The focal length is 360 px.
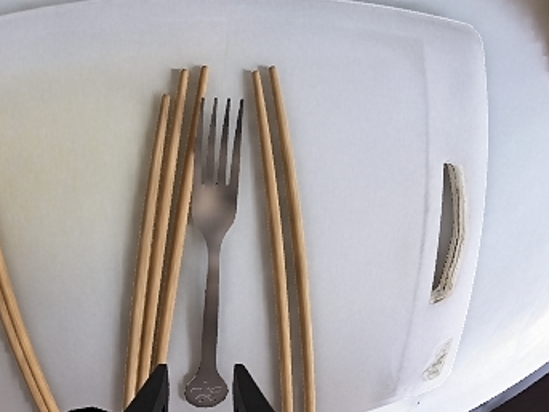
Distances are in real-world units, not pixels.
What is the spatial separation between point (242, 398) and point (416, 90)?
0.186 metres

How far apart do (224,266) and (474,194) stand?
176mm

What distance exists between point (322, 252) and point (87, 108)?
0.144 m

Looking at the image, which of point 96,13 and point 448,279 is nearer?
point 96,13

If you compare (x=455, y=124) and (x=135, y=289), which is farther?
(x=455, y=124)

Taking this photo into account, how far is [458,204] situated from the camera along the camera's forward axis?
0.235m

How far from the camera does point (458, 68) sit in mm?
206

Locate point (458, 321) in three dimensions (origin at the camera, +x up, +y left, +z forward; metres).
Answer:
(-0.088, -0.147, 0.252)

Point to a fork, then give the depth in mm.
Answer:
(205,387), 196 mm

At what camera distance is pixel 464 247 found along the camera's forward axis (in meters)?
0.236

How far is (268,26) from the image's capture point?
16.7 centimetres

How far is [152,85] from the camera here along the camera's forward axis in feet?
0.517

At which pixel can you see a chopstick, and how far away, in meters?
(300,276), 0.194 meters

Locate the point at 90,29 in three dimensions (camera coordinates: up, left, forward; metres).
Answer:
(0.085, 0.085, 0.143)

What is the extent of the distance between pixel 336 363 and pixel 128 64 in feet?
0.705

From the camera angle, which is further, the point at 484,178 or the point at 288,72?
the point at 484,178

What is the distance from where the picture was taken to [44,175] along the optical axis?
0.493 feet

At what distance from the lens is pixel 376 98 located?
19.2 centimetres

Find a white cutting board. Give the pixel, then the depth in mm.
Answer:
(384, 326), 228 mm

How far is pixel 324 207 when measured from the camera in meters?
0.196
